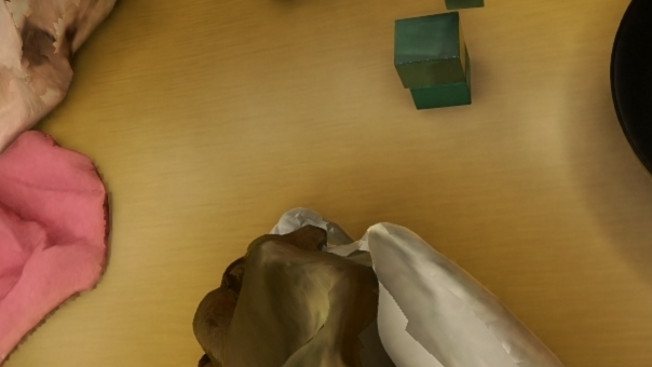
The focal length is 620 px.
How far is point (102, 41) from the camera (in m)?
0.505
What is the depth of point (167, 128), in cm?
45.4
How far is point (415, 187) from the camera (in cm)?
38.0
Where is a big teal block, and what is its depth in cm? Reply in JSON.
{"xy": [439, 50], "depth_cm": 34.6}
